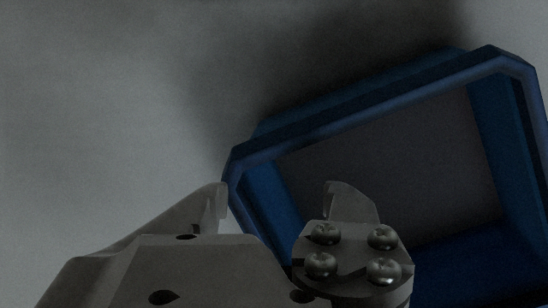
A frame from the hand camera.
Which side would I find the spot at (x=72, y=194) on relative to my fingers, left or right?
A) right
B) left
B
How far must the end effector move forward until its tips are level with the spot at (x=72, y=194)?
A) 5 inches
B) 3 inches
B
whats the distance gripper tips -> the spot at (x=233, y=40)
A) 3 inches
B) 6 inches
A
